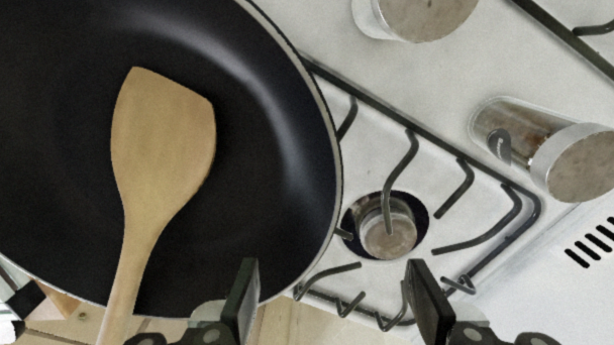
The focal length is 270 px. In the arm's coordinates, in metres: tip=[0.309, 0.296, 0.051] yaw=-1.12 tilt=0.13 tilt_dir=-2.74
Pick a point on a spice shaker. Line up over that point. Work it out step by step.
Spice shaker: at (492, 130)
Where the gripper would land: (327, 211)
Offset right in the image: about 0.119 m
Offset up in the image: about 0.047 m
Image right, in the arm's axes = (cos(yaw), sin(yaw)) = (cos(-1.12), sin(-1.12)) = (0.436, -0.900)
Image up, in the arm's axes = (-sin(yaw), cos(yaw)) = (0.900, 0.436)
Move = offset right * image right + offset up * image up = 0.119 * (0.436, -0.900) + 0.047 * (0.900, 0.436) = (0.094, -0.087) m
New position = tip + move = (0.309, 0.296) + (0.094, -0.087) = (0.403, 0.209) m
Length of the move = sqrt(0.094^2 + (-0.087)^2) = 0.128 m
Already lined up (within 0.02 m)? 0.128 >= 0.02, so no
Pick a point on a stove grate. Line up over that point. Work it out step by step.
Stove grate: at (322, 73)
Where the gripper would land: (327, 211)
Offset right in the image: about -0.003 m
Offset up in the image: about 0.081 m
Image right, in the arm's axes = (cos(yaw), sin(yaw)) = (cos(-1.12), sin(-1.12)) = (0.436, -0.900)
Image up, in the arm's axes = (-sin(yaw), cos(yaw)) = (0.900, 0.436)
Move = offset right * image right + offset up * image up = -0.003 * (0.436, -0.900) + 0.081 * (0.900, 0.436) = (0.072, 0.038) m
New position = tip + move = (0.309, 0.296) + (0.072, 0.038) = (0.381, 0.334) m
Length of the move = sqrt(0.072^2 + 0.038^2) = 0.081 m
Already lined up (within 0.02 m)? 0.081 >= 0.02, so no
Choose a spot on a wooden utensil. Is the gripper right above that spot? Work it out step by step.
Wooden utensil: at (150, 120)
Where the gripper would land: (327, 211)
Offset right in the image: about -0.122 m
Offset up in the image: about 0.056 m
Image right, in the arm's axes = (cos(yaw), sin(yaw)) = (cos(-1.12), sin(-1.12)) = (0.436, -0.900)
Image up, in the arm's axes = (-sin(yaw), cos(yaw)) = (0.900, 0.436)
Move = offset right * image right + offset up * image up = -0.122 * (0.436, -0.900) + 0.056 * (0.900, 0.436) = (-0.003, 0.134) m
New position = tip + move = (0.309, 0.296) + (-0.003, 0.134) = (0.306, 0.430) m
Length of the move = sqrt((-0.003)^2 + 0.134^2) = 0.134 m
Lined up (within 0.02 m)? 0.134 >= 0.02, so no
